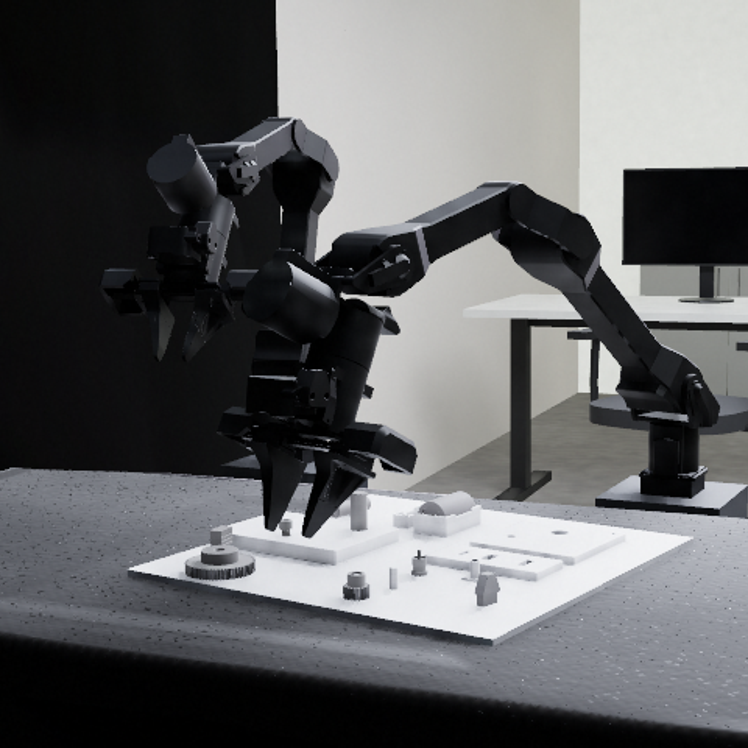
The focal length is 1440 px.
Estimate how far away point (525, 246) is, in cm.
145.6
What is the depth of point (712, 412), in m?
1.62
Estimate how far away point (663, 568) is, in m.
1.31
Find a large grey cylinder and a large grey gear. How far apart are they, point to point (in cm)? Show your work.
Large grey cylinder: at (466, 502), depth ~ 145.0 cm
Large grey gear: at (209, 563), depth ~ 127.9 cm
Difference in the image plane ~ 24.1 cm
Depth difference = 145.0 - 127.9 = 17.1 cm
Straight-line distance = sqrt(difference in the image plane**2 + depth difference**2) = sqrt(24.1**2 + 17.1**2) = 29.6 cm
